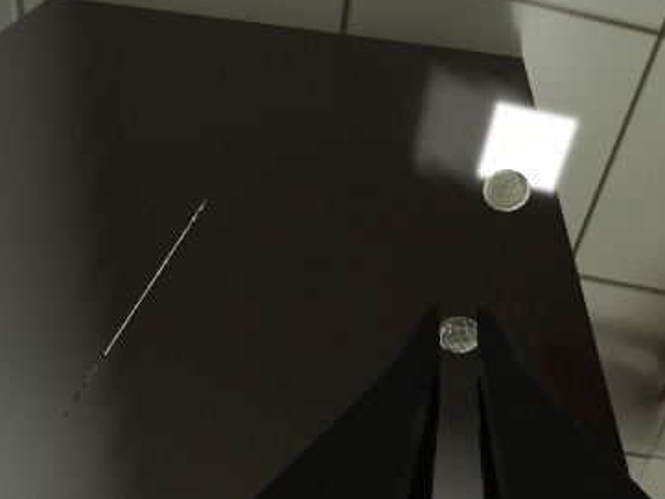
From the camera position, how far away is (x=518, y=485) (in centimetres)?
8.1

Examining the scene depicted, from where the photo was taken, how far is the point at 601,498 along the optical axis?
76mm

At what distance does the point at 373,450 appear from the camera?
0.09 m

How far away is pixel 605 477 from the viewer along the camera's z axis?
0.262 feet

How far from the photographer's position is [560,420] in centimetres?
9.4

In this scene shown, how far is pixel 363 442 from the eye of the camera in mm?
96

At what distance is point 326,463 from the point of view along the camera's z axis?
92 mm
